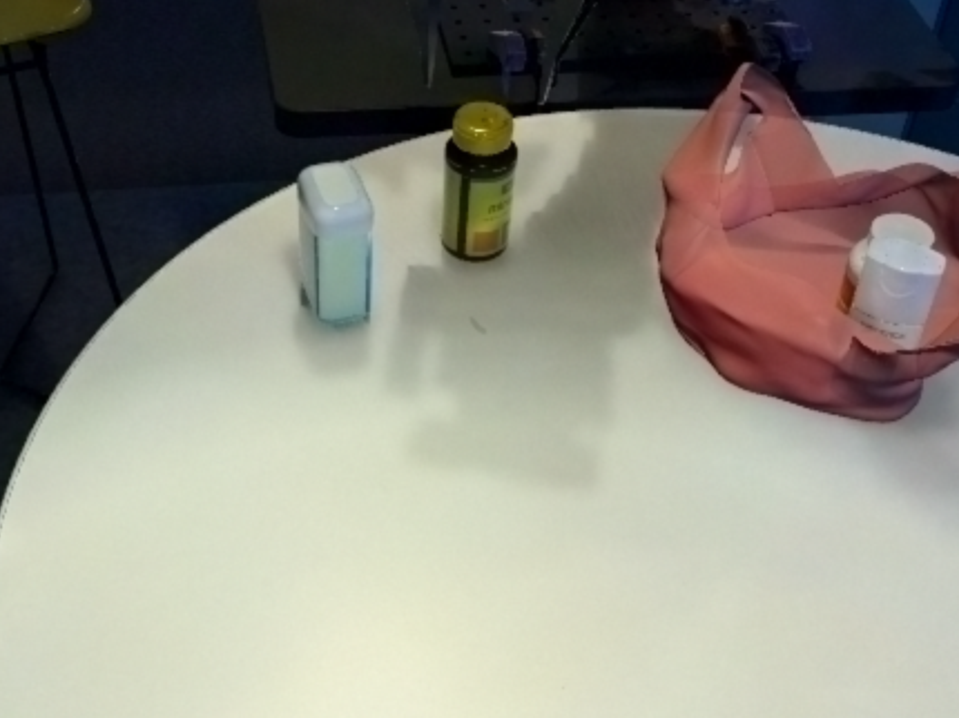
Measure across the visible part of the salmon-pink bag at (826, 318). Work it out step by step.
True size ≈ 17.9 cm
Edge pixels: (786, 401), (901, 165)
Apparent size = √((901 - 786)² + (401 - 165)²) = 263 px
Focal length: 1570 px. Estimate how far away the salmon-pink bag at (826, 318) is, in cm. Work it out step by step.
Depth = focal length × true size / apparent size = 1570 × 17.9 / 263 = 106.9 cm
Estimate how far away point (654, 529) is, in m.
0.938
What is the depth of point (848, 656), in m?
0.875
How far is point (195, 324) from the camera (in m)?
1.059
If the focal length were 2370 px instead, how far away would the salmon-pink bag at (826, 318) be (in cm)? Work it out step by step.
Depth = focal length × true size / apparent size = 2370 × 17.9 / 263 = 161.3 cm
